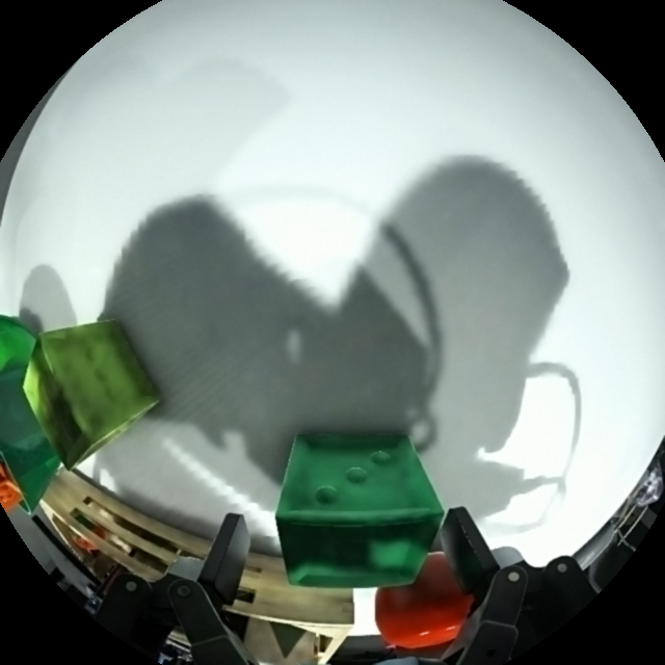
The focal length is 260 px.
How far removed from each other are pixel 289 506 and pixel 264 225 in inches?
4.26

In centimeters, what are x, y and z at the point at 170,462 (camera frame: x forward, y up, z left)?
(12.3, -8.1, 10.0)

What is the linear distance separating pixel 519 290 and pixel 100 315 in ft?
0.763

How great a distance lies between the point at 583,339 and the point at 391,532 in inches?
6.12

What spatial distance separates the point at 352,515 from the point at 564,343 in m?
0.144

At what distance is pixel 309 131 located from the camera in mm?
94

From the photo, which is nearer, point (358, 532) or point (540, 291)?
point (358, 532)

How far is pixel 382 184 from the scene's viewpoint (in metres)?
0.098

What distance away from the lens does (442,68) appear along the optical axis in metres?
0.083

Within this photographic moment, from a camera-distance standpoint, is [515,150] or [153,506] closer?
[515,150]

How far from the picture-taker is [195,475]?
0.407 feet

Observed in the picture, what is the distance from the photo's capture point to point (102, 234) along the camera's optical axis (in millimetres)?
102

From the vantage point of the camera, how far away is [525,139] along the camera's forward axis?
8.9cm

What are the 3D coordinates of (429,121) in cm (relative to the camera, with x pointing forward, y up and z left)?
(9.1, 10.5, -4.8)

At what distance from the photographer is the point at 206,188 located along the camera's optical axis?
9.9 centimetres

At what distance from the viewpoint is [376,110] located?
0.091 metres

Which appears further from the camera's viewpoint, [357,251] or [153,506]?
[153,506]
